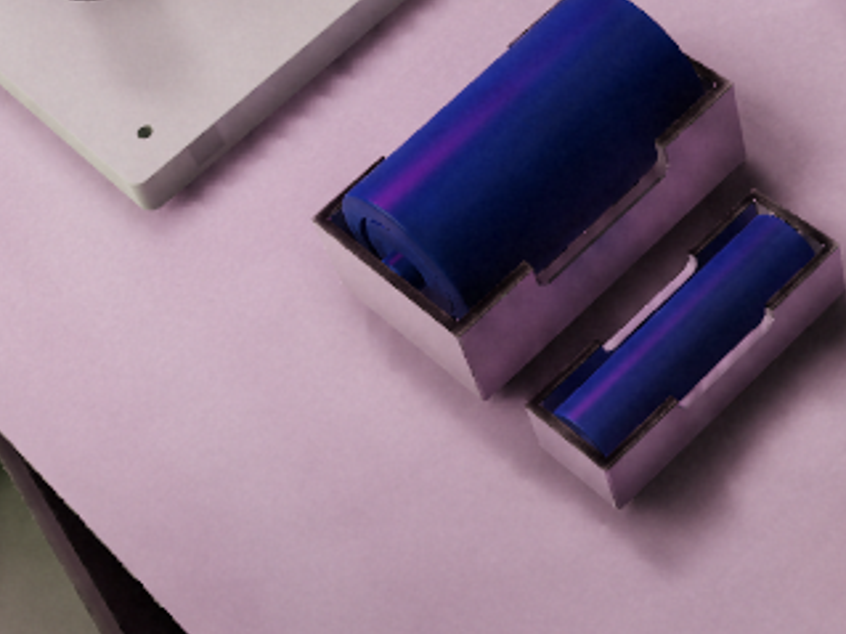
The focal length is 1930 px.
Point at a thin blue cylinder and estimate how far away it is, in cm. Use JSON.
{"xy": [632, 372], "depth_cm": 30.6}
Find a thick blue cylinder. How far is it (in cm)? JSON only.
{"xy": [529, 128], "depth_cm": 31.9}
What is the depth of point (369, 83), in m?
0.379
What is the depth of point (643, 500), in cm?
30.8
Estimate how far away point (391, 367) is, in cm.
33.7
